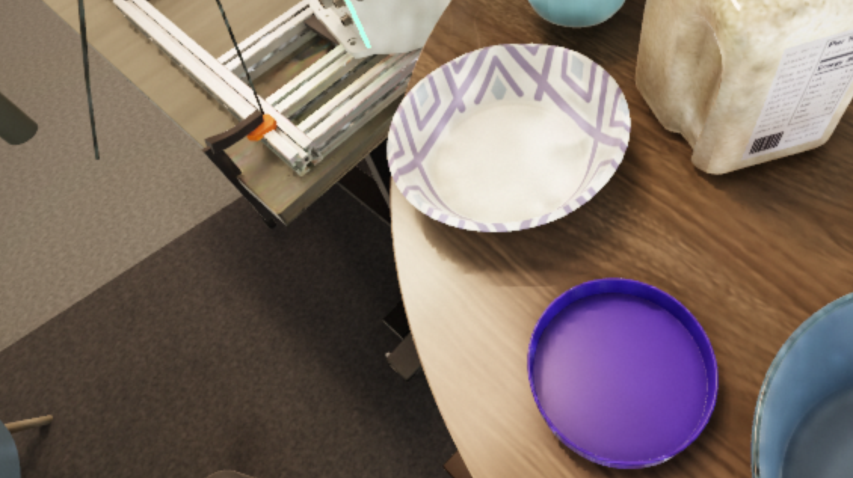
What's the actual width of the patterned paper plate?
approx. 14.9 centimetres
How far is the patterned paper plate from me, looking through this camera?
approx. 41.0 centimetres
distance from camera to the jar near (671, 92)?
approx. 35.2 centimetres
